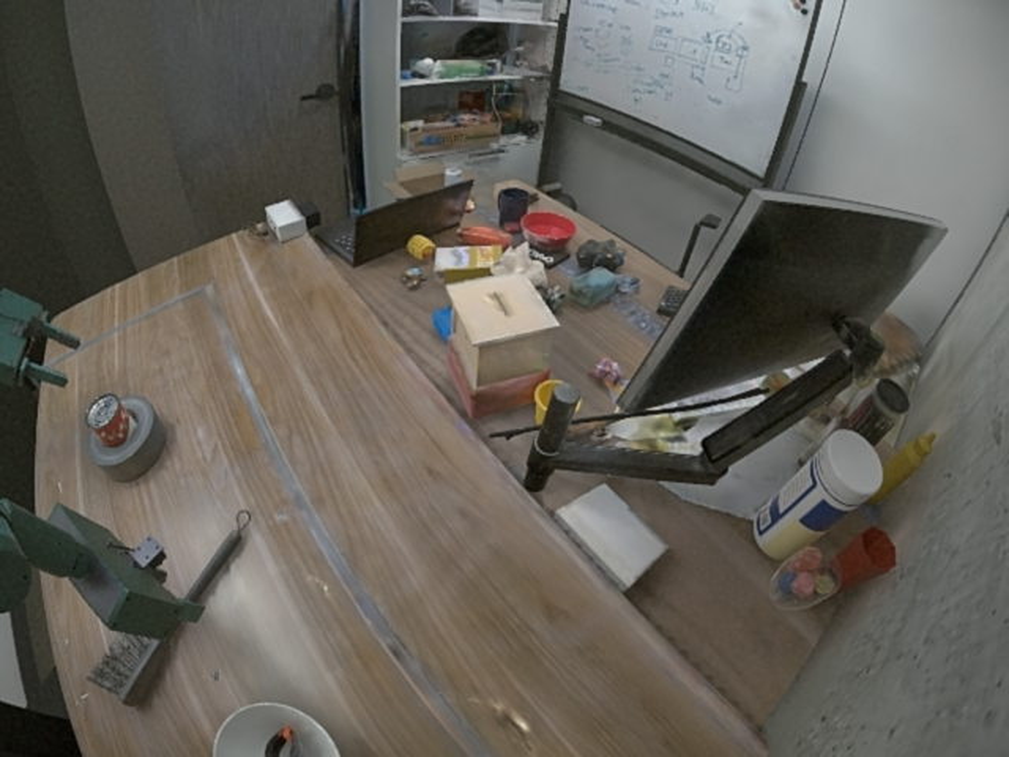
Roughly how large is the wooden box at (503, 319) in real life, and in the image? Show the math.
True span ≈ 17.7 cm
Opposite edges: (493, 276), (517, 378)
Span in pixels = √((517 - 493)² + (378 - 276)²) = 105 px
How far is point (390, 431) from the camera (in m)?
0.658
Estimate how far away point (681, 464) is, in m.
0.601
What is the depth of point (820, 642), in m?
0.540
